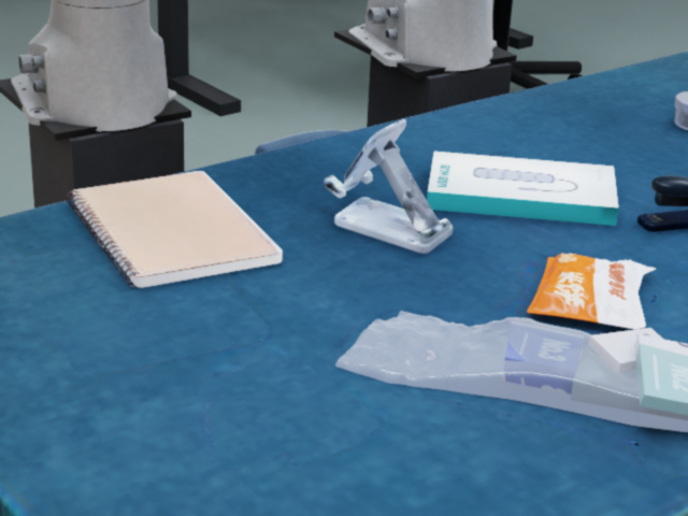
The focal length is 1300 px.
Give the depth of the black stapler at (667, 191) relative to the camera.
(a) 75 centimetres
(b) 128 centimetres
b

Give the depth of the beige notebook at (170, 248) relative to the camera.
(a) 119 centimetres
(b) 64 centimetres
a

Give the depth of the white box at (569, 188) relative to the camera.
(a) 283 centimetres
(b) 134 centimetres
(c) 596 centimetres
b

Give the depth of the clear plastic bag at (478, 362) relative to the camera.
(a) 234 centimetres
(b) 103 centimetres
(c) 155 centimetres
b

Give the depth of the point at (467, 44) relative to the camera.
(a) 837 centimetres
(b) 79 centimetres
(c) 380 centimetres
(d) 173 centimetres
d

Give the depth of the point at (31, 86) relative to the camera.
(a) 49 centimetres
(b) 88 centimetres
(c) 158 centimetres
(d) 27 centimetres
c

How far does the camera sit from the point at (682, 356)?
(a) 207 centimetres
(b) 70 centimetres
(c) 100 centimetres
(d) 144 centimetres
c

